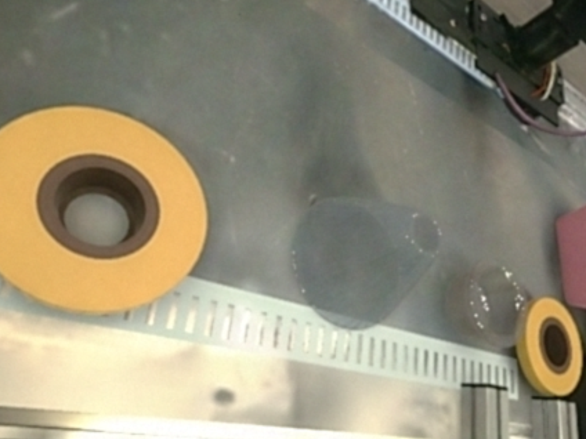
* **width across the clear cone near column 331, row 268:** 99 millimetres.
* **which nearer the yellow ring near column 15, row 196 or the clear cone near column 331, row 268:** The yellow ring.
